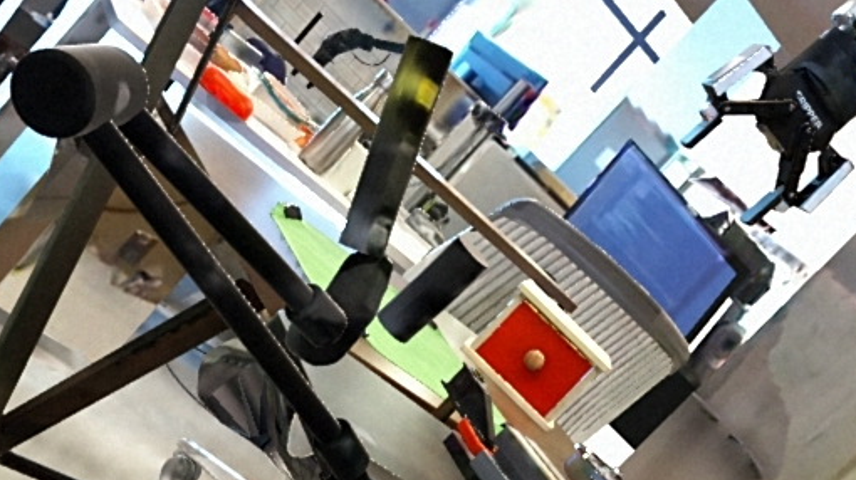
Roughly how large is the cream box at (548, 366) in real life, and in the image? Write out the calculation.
True size ≈ 13.4 cm
Opposite edges: (497, 315), (577, 395)
Size in the image = sqrt((577 - 497)^2 + (395 - 315)^2) = 113 px
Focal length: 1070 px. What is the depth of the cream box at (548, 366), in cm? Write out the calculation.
Depth = focal length * true size / size in the image = 1070 * 13.4 / 113 = 126.9 cm
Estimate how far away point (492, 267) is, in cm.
164.2
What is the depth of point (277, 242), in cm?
95.8
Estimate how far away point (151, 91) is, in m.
1.085
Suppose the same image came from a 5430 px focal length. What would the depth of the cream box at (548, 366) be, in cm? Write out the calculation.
Depth = focal length * true size / size in the image = 5430 * 13.4 / 113 = 643.9 cm
